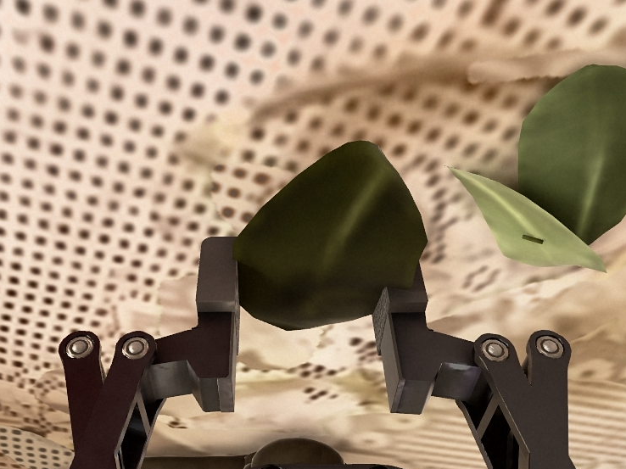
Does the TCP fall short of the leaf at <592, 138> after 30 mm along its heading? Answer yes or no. Yes
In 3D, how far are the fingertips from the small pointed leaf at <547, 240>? About 9.1 cm from the small pointed leaf at <547, 240>.
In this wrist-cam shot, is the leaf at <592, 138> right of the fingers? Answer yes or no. Yes
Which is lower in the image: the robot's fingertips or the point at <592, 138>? The robot's fingertips are lower in the image.
